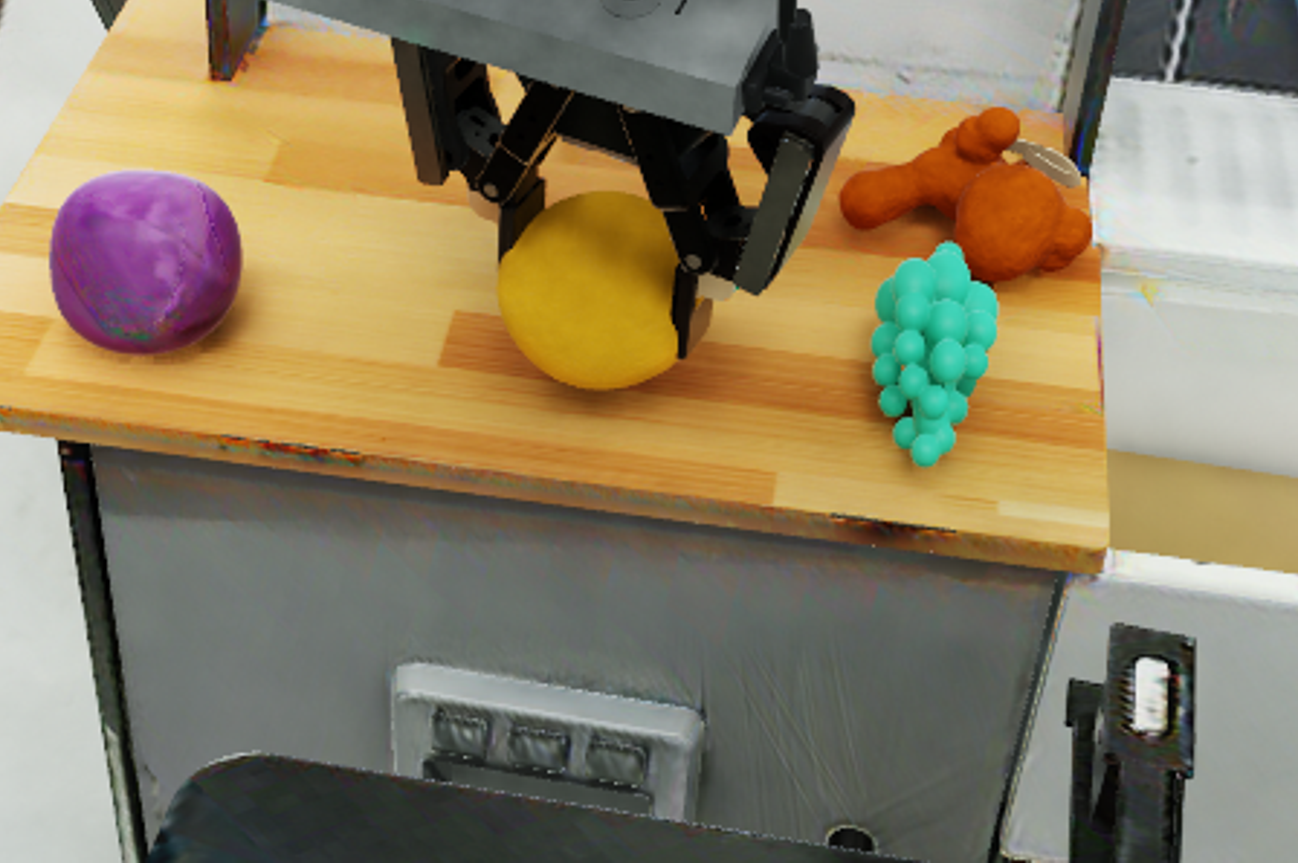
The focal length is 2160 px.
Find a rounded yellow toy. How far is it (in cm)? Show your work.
Pixel: (566, 276)
Endpoints: (588, 191), (588, 387)
Size in the image = 387 - 191 = 196 px
Real size: about 6.4 cm
Depth = focal length * real size / size in the image = 2160 * 6.4 / 196 = 70.5 cm
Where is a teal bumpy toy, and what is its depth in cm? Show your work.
Pixel: (951, 308)
Endpoints: (872, 348), (987, 361)
Size in the image = sqrt((987 - 872)^2 + (361 - 348)^2) = 116 px
Real size: about 3.8 cm
Depth = focal length * real size / size in the image = 2160 * 3.8 / 116 = 70.8 cm
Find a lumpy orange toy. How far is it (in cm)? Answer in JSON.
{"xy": [1021, 221], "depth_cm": 75.4}
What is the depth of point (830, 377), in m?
0.729
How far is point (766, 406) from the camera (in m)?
0.716
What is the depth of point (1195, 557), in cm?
80.3
